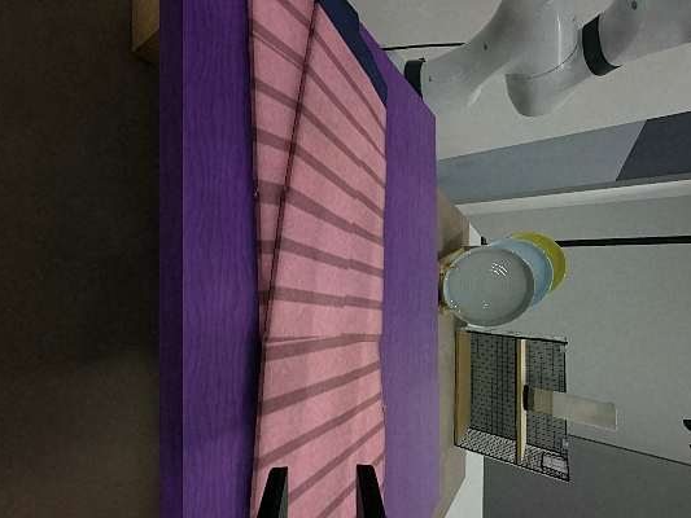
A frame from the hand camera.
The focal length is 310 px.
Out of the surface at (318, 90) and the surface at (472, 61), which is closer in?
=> The surface at (318, 90)
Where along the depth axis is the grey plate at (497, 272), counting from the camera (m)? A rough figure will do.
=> 0.72 m
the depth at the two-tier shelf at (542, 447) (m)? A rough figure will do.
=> 0.90 m
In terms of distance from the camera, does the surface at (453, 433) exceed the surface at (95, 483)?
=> Yes
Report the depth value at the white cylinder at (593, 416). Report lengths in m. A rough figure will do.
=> 0.76 m
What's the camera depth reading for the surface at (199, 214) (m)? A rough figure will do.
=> 0.13 m
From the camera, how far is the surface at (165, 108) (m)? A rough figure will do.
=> 0.13 m
